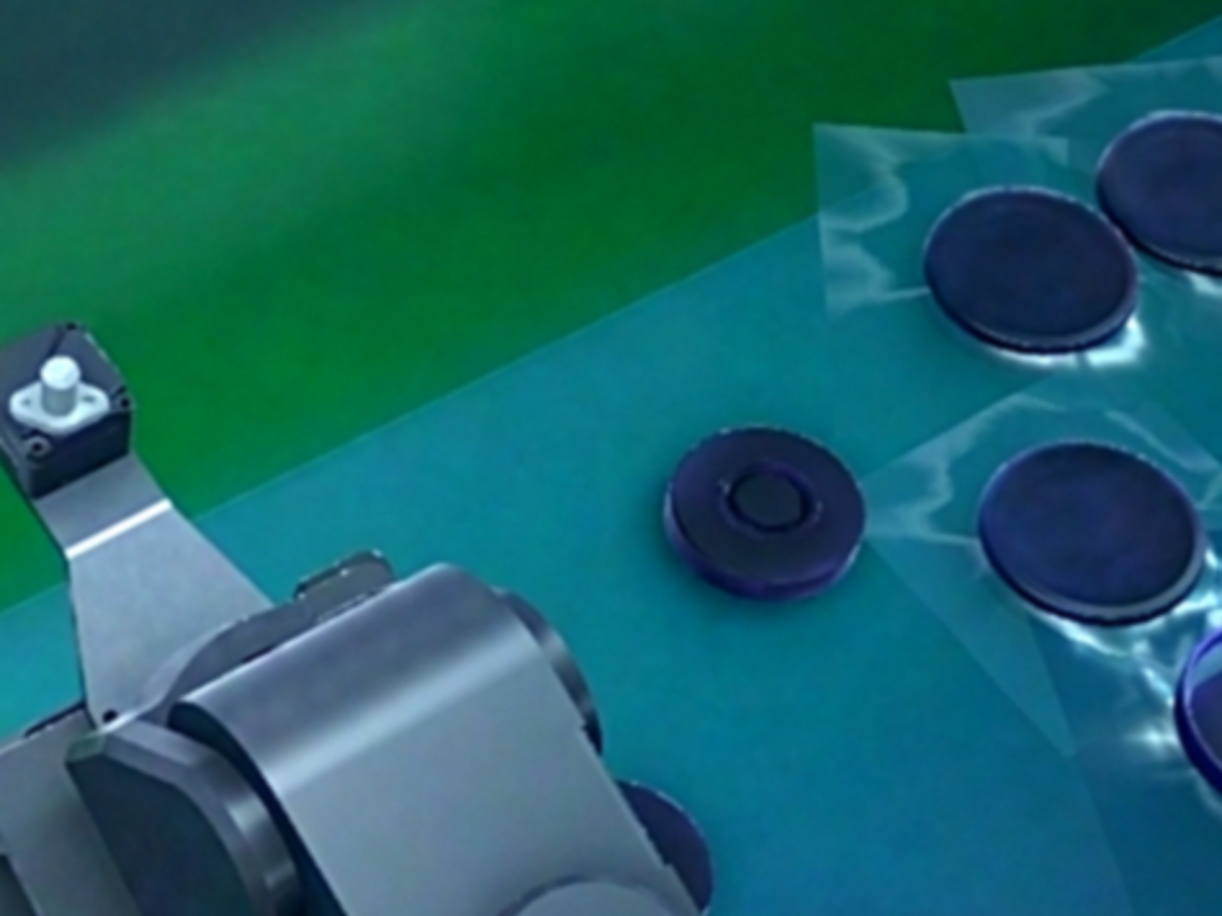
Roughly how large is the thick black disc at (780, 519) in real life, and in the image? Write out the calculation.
True size ~ 5.4 cm
Edge pixels: (672, 483), (858, 545)
Size in pixels = sqrt((858 - 672)**2 + (545 - 483)**2) = 196 px
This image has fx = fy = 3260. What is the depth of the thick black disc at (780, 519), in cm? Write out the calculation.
Distance = focal length * true size / size in pixels = 3260 * 5.4 / 196 = 89.8 cm
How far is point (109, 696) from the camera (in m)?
0.68
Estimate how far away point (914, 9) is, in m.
1.03
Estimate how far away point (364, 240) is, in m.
0.97
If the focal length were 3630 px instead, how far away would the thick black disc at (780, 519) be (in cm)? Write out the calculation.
Distance = focal length * true size / size in pixels = 3630 * 5.4 / 196 = 100.0 cm
